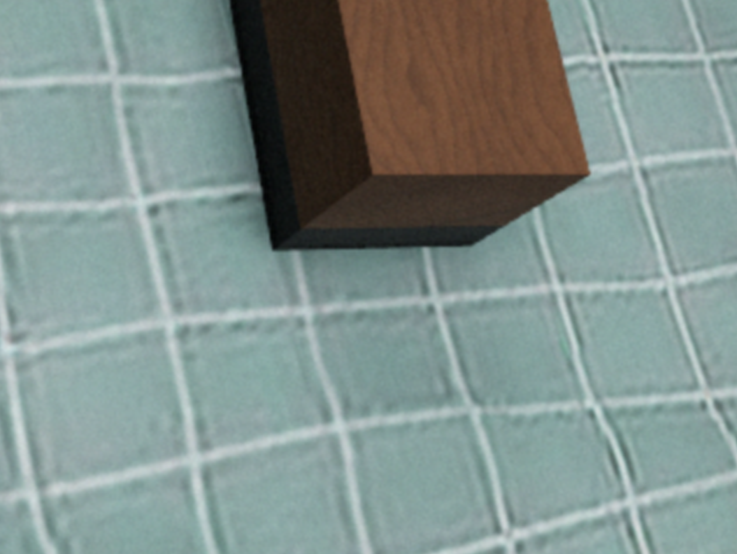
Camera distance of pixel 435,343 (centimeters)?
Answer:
46.7 centimetres
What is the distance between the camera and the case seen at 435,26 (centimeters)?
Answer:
42.2 centimetres
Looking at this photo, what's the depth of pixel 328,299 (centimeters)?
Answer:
45.3 centimetres
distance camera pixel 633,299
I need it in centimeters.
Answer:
51.0 centimetres
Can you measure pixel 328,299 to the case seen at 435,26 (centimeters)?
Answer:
8.9 centimetres
